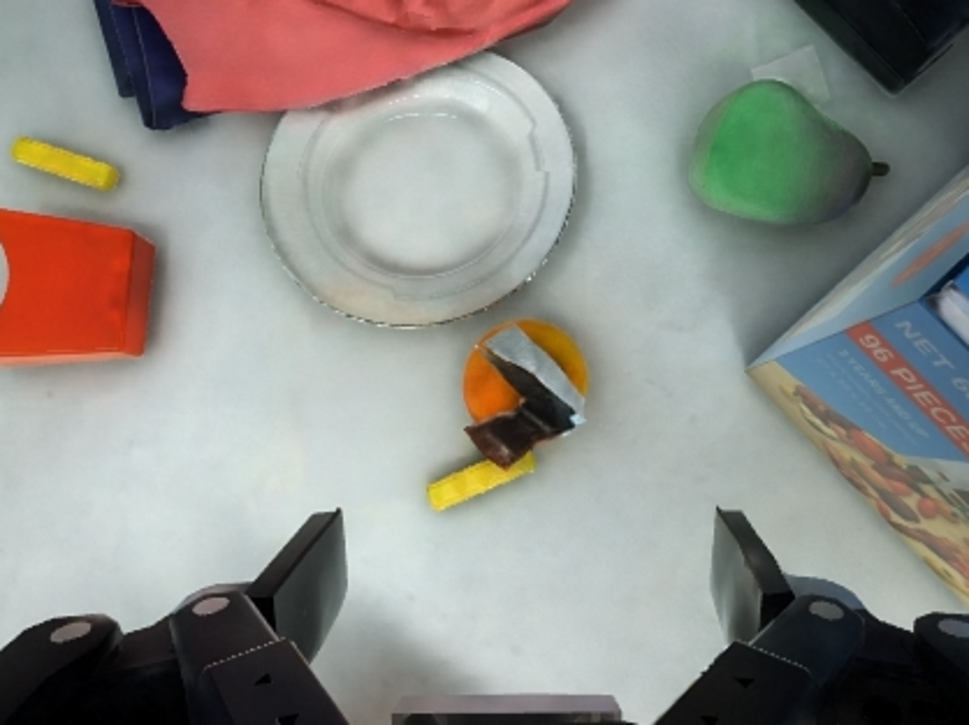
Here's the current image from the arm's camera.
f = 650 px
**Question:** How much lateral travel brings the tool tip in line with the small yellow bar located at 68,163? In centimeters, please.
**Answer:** left: 24.4

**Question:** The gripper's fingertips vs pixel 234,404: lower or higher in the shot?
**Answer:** lower

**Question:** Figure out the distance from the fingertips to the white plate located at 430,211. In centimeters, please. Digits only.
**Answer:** 21.4

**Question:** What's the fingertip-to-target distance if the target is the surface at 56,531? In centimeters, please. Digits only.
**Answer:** 28.3

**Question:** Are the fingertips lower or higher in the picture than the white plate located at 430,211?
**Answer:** lower

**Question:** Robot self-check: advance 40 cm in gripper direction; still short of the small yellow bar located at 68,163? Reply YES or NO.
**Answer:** NO

